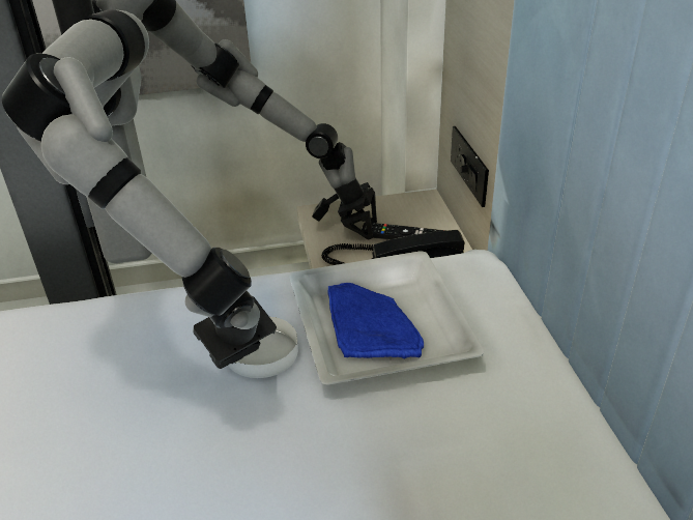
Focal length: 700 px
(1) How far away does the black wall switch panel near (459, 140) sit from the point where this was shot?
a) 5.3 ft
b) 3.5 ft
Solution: a) 5.3 ft
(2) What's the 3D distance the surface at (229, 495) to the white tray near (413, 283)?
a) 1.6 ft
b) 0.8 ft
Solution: a) 1.6 ft
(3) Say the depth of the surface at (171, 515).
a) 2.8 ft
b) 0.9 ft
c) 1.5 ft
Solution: a) 2.8 ft
